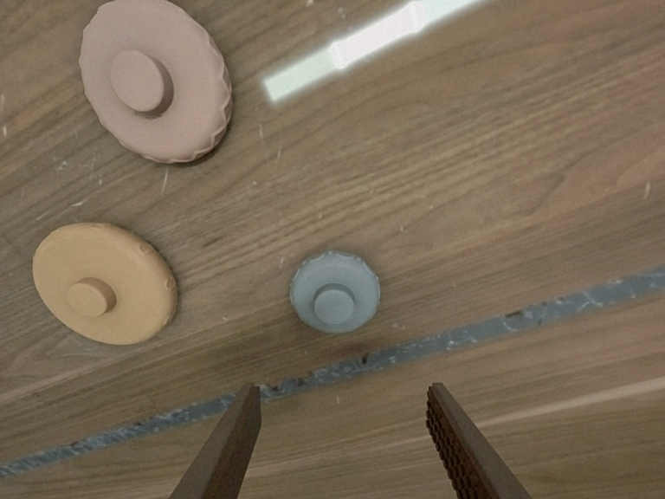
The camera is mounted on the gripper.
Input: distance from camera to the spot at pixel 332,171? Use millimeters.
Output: about 168 millimeters
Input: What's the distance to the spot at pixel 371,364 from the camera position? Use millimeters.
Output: about 222 millimeters
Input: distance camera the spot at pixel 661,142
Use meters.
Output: about 0.154 meters
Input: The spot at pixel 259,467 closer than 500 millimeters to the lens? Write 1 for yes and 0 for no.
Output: 1
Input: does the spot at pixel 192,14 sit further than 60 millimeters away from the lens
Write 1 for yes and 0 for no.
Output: 1
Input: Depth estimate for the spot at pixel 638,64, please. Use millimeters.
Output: about 141 millimeters
